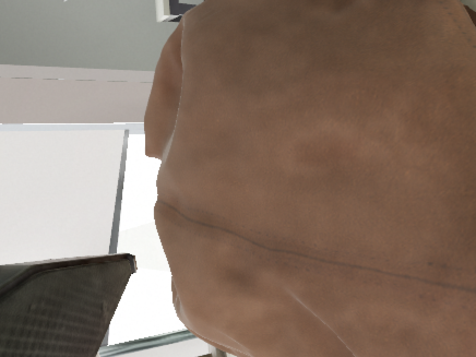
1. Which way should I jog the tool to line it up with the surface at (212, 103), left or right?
left
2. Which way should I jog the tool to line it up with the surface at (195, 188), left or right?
left
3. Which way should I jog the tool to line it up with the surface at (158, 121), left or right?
left
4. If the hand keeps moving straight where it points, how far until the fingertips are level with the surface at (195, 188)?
roughly 3.2cm
